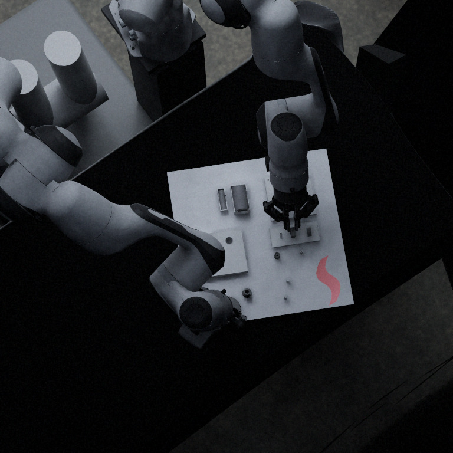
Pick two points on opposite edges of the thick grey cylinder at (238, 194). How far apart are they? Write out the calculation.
Actual size ≈ 6.2 cm
Endpoints: (237, 185), (241, 210)
Apparent size = √((241 − 237)² + (210 − 185)²) = 25 px
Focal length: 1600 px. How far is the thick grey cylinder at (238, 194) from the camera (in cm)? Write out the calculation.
Distance = focal length × actual size / apparent size = 1600 × 6.2 / 25 = 396.8 cm
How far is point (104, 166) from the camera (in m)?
3.809
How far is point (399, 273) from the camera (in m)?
3.768
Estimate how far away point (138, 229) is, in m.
3.281
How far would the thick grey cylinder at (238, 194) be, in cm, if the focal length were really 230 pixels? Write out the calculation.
Distance = focal length × actual size / apparent size = 230 × 6.2 / 25 = 57.0 cm
